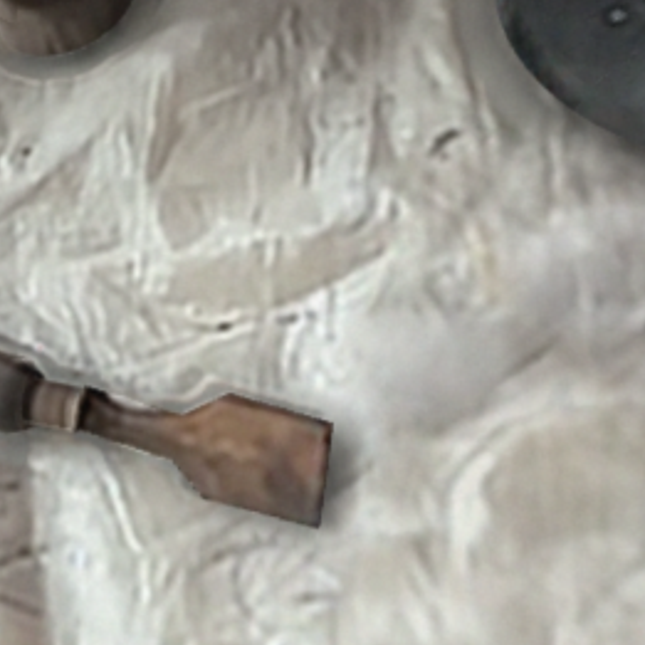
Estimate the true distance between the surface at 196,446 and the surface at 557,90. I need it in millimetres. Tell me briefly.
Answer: Best guess: 203 millimeters.
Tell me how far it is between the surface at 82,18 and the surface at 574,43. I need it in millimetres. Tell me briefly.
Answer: Around 212 millimeters.
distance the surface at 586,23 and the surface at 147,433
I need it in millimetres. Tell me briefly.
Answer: Around 233 millimeters.
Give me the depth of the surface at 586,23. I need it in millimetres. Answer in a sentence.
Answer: That's 283 millimeters.
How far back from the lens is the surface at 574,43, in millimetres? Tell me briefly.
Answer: Maybe 279 millimeters.
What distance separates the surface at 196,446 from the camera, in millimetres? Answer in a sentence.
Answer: Its depth is about 190 millimeters.
